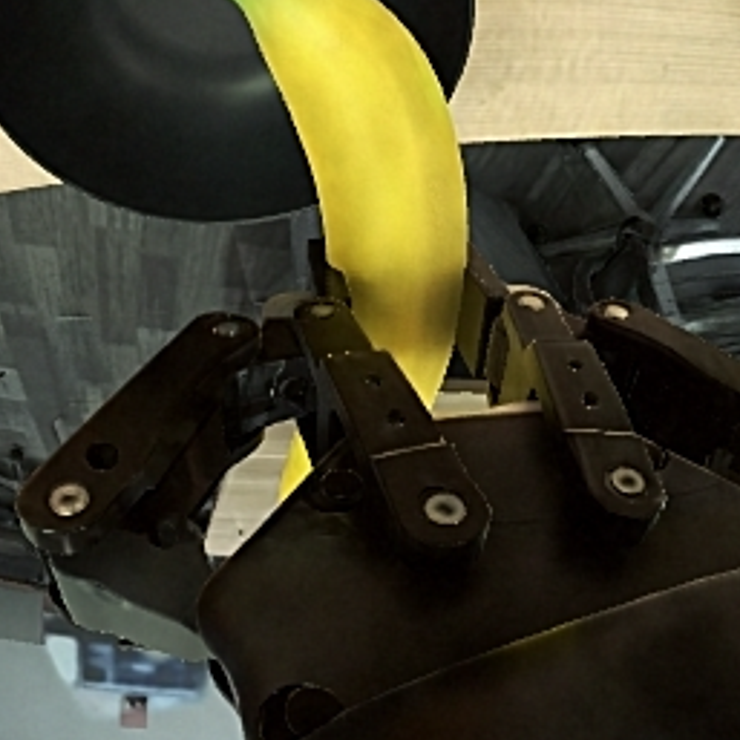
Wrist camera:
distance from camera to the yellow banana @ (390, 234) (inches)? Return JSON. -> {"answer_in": 5.0}
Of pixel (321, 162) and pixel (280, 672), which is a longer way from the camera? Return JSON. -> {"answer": "pixel (321, 162)"}
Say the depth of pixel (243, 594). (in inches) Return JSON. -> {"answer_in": 2.6}
